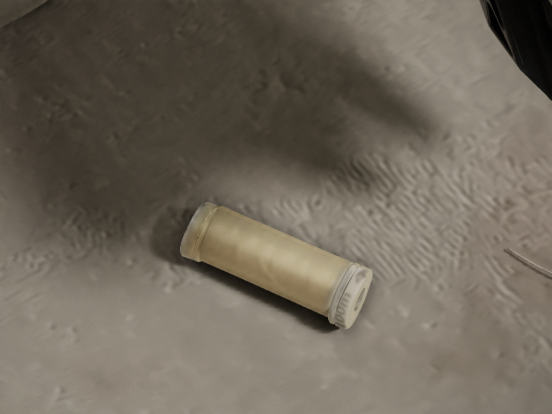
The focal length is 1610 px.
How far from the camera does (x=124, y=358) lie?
0.450 m

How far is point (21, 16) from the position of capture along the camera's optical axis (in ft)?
1.616

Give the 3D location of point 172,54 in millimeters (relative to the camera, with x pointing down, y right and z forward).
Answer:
(-46, -31, 482)

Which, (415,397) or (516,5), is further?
(415,397)

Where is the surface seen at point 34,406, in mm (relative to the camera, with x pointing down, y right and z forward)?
(54, -66, 439)

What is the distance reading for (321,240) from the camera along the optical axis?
462 millimetres

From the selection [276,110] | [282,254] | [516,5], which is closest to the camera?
[516,5]

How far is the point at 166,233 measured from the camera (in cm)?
46.3

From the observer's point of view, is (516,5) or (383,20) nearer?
(516,5)

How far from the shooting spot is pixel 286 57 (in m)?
0.477

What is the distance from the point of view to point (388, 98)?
472mm

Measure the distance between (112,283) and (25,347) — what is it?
0.100 ft

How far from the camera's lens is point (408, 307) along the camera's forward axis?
17.77 inches

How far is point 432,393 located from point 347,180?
0.068 m

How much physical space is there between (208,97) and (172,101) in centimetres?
1.1

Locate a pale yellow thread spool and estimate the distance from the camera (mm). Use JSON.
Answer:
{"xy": [347, 289], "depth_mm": 433}

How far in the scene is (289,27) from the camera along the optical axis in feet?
1.576

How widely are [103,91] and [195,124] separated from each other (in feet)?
0.101
